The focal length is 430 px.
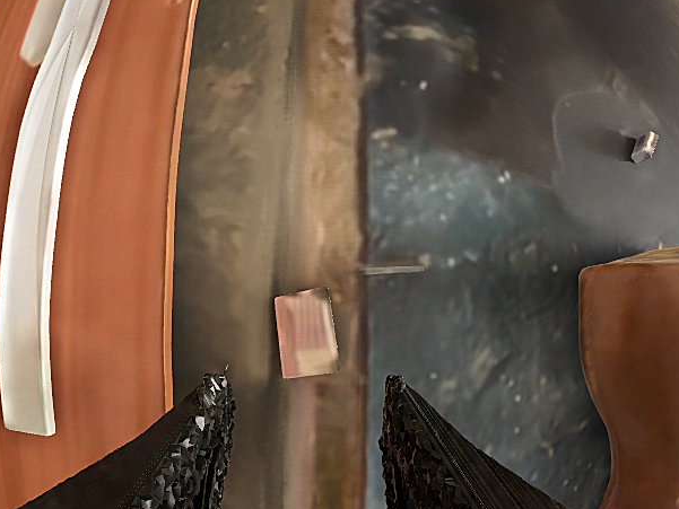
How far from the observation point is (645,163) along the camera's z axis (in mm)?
201

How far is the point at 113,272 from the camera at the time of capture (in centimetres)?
13.6

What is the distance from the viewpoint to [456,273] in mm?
176

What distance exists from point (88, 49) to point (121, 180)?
6.4 cm

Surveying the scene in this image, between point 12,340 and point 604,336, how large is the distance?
0.230 m

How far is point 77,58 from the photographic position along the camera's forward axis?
141mm

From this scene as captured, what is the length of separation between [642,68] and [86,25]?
0.311 m

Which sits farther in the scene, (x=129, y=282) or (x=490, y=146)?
(x=490, y=146)

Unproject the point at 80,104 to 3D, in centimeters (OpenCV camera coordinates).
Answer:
(-10.2, -6.4, 14.4)

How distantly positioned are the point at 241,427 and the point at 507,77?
20.6 cm

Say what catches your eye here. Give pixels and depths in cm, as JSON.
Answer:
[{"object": "long narrow strip", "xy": [33, 174], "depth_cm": 13.1}, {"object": "wooden mallet", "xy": [634, 344], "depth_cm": 13.6}]

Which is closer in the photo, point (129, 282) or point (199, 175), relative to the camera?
point (129, 282)

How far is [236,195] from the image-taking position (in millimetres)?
171

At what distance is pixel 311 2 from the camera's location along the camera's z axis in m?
0.194

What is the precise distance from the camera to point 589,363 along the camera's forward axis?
0.535 ft

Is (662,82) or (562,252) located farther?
(662,82)

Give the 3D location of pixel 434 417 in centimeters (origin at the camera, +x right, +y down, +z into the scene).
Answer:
(1.8, 3.0, 7.5)

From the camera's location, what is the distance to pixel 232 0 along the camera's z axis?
187 mm
